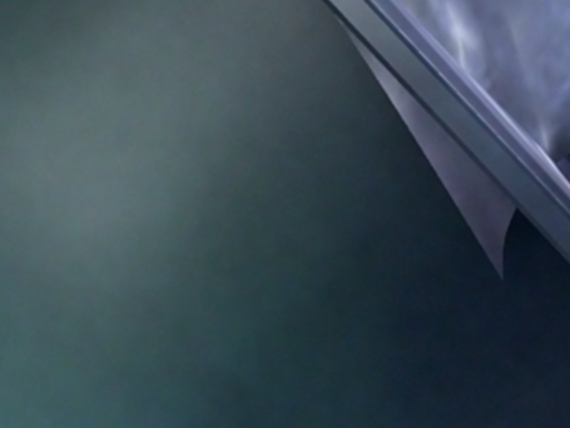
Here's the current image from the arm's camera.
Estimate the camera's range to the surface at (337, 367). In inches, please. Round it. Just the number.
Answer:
10
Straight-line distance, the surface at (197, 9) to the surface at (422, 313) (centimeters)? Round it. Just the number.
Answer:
8
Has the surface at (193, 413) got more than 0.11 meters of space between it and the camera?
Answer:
Yep.
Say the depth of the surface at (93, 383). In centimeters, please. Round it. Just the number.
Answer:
26
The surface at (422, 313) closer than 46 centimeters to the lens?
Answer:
Yep.
